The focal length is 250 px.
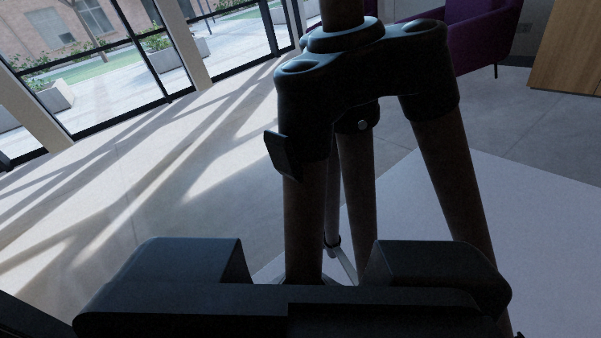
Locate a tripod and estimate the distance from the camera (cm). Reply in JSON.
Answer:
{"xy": [332, 97], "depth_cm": 8.3}

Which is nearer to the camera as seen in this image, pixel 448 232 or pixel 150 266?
pixel 150 266

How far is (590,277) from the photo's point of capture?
0.380 meters

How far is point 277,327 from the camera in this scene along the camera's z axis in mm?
35

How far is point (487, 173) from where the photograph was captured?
579 millimetres

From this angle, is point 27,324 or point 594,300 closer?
point 594,300

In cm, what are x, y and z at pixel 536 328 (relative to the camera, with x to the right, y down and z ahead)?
(32.4, 21.9, 34.7)

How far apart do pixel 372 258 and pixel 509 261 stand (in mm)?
517

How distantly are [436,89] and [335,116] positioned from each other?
0.038 m

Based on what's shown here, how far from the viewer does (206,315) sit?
0.113ft

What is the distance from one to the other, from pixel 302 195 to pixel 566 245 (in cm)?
56.2

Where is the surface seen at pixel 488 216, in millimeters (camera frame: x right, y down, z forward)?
(368, 93, 493)

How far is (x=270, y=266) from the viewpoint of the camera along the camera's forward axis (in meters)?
0.508

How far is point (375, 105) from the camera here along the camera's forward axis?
0.105 meters

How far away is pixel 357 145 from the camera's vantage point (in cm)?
11.6

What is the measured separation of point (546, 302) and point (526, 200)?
211 millimetres

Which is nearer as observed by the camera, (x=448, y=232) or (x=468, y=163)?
(x=468, y=163)

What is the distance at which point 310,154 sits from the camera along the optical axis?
8.9 centimetres
